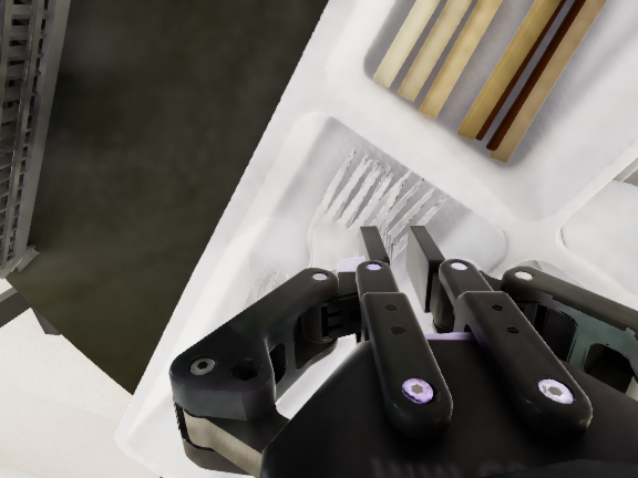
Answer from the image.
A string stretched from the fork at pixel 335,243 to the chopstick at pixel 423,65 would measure 89 millimetres.
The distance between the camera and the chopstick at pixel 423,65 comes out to 145 millimetres.
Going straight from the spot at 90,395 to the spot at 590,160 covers 2048 millimetres.
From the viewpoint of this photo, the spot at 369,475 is 64 millimetres away.
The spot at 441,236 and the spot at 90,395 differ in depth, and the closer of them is the spot at 441,236.
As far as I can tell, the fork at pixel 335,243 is 193 millimetres from the camera.
